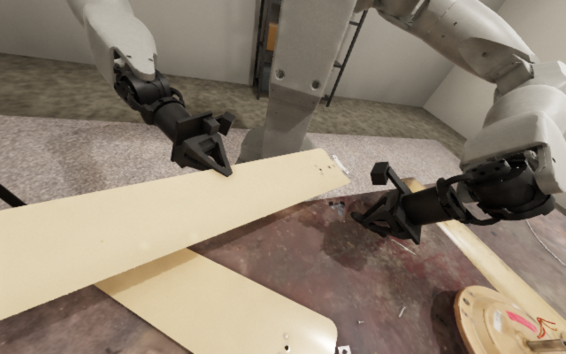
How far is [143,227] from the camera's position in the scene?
0.231 meters

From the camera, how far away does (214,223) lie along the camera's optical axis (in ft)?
0.898

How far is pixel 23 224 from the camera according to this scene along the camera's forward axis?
0.612ft

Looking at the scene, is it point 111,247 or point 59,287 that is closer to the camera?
point 59,287

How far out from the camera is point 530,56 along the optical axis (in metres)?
0.451

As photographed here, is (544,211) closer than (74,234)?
No

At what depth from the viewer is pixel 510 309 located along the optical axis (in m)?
0.367

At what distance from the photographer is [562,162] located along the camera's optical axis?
0.239 meters

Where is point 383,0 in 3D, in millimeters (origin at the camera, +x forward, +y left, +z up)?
(533, -282, 496)

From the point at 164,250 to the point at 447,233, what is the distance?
0.730 m

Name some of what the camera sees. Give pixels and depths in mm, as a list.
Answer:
- beige fan blade [84,234]: 203 mm

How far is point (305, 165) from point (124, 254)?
369mm

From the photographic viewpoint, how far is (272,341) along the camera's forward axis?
0.303 m

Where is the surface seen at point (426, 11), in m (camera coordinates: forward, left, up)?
(0.487, -0.370, 0.424)

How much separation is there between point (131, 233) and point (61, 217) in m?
0.066

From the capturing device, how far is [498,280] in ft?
1.609

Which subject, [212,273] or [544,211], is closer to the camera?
[544,211]

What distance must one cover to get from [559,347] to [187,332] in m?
0.572
